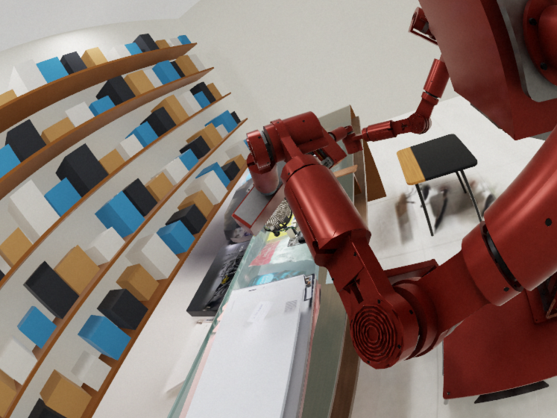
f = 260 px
What's the range from the camera to the small black-topped seat near (452, 149)?
121.5 cm.
Quick one: the point at (288, 331) or the black rectangular box near (207, 307), which is farther out from the camera?
The black rectangular box near (207, 307).
Depth estimate for the point at (449, 393), please.
55.9 cm.
Let me know the depth of the point at (419, 11).
53.4 cm.
How far does the point at (372, 332) lie from the point of view of this shot?
18.6 cm.
How far away from the viewer does the point at (453, 159) sit?
115.2 cm.
Tell me how far into the scene the point at (309, 339) sits, measured from the camera.
43.3 cm.
